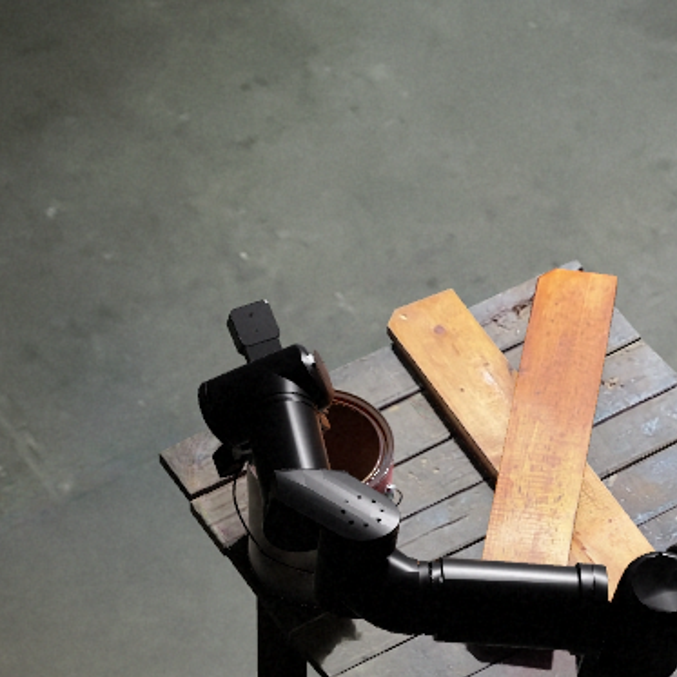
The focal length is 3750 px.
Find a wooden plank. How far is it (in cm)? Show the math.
Pixel: (558, 374)
Endpoints: (510, 410), (593, 425)
Apparent size = √((593 − 510)² + (425 − 410)²) = 84 px
True size ≈ 10.2 cm
Distance = focal length × true size / apparent size = 3750 × 10.2 / 84 = 455.4 cm
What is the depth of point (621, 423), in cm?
455.2
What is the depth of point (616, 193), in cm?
595.3
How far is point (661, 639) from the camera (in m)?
3.711
